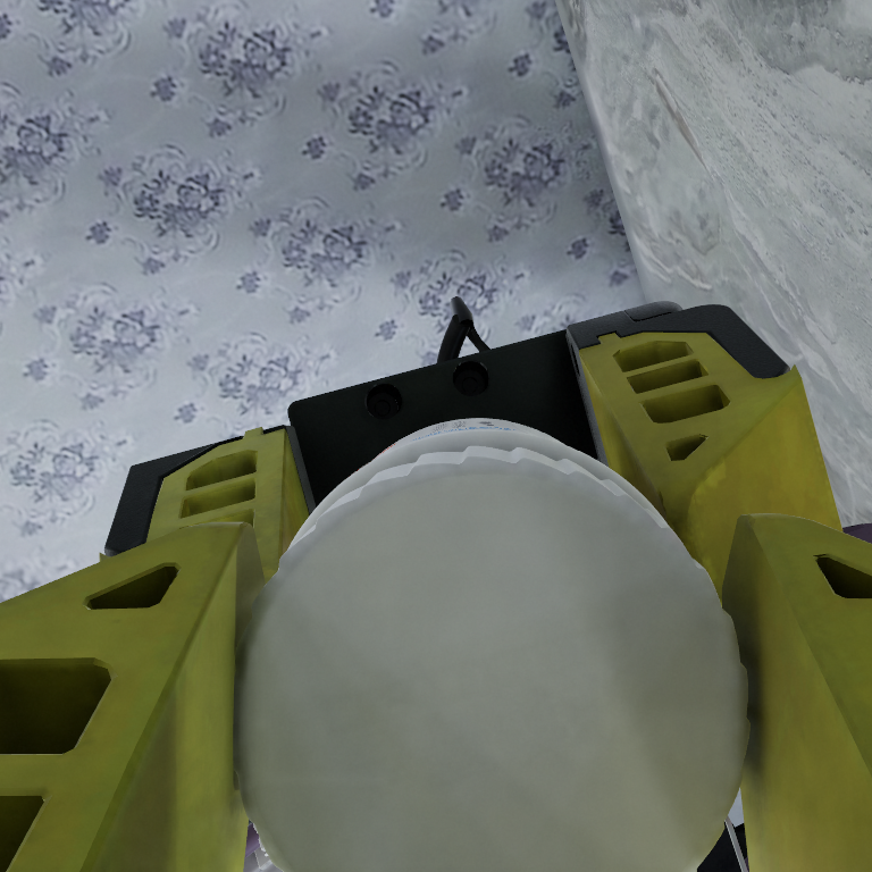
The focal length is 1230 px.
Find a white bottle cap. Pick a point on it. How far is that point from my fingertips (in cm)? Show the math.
Where the fingertips would meet: pixel (493, 560), depth ≈ 10.5 cm
White bottle cap: pixel (411, 685), depth ≈ 9.5 cm
Ahead = object depth - fingertip depth = 9.5 - 10.5 = -1.0 cm
Right of the fingertips ≈ -0.6 cm
Down from the fingertips ≈ 0.9 cm
Straight-line distance = √(ahead² + right² + down²) = √((-1.0)² + (-0.6)² + 0.9²) = 1.5 cm
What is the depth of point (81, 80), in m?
0.655
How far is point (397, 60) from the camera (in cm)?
69.4
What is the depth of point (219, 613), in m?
0.090
